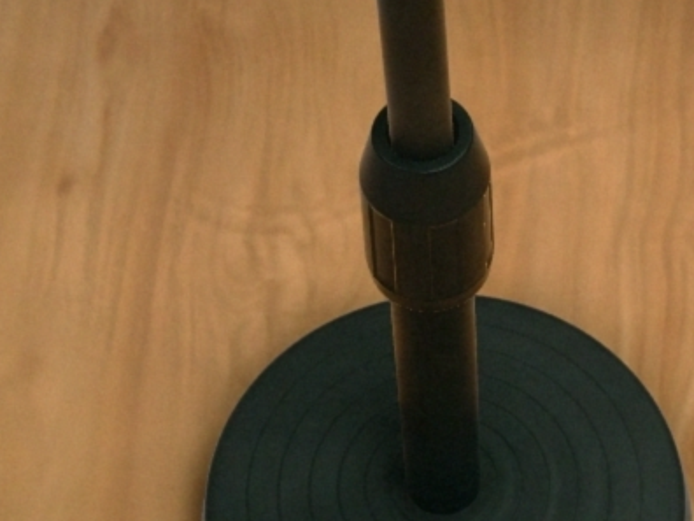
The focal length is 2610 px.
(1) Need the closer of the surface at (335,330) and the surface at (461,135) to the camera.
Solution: The surface at (461,135).
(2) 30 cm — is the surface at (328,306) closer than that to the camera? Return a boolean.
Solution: False
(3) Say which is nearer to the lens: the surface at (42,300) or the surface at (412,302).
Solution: The surface at (412,302).
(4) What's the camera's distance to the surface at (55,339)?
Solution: ~63.1 cm.
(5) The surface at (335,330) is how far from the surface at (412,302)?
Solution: ~11.3 cm.
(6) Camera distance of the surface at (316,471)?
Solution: ~58.4 cm.
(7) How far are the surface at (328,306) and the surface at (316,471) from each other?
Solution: ~5.9 cm.
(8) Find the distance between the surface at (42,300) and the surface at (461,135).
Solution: ~19.6 cm.
